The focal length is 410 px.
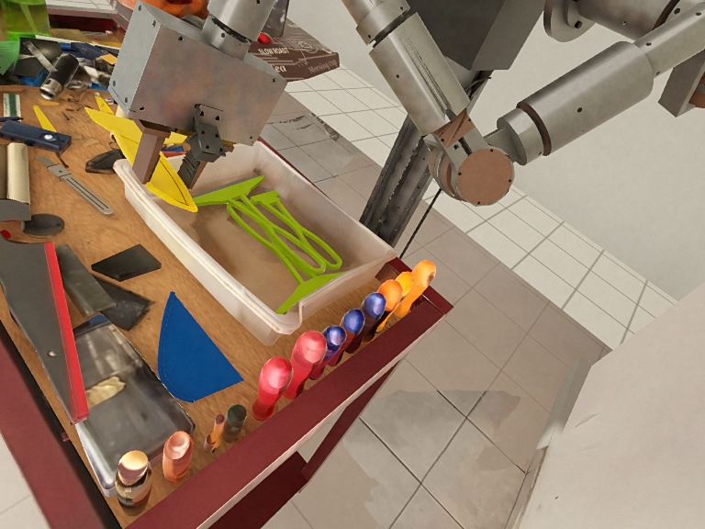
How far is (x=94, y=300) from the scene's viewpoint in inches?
17.70

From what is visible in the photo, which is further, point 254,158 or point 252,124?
point 254,158

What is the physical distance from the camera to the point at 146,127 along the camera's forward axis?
374 millimetres

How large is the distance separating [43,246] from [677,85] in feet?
2.677

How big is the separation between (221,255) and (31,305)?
0.220 m

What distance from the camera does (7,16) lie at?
0.719 m

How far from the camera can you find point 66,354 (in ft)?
1.215

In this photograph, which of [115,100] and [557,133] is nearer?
[115,100]

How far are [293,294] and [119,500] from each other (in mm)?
296

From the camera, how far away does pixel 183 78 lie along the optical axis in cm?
35.8

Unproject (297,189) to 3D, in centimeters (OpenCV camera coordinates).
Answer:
(-9.0, -12.4, 67.3)

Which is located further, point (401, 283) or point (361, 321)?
point (401, 283)

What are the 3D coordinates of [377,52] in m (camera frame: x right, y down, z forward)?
(0.024, -0.203, 0.390)

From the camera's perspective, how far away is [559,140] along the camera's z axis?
1.529ft

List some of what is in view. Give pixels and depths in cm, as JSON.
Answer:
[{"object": "small orange-brown cylinder", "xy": [208, 444], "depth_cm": 36.3}, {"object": "yellow plastic scraper", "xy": [173, 188], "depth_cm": 45.2}, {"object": "wide green squeegee", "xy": [306, 289], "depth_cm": 56.5}]

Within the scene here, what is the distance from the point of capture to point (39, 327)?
384 mm

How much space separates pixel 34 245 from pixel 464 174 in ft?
1.587

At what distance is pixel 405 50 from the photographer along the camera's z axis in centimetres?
37.9
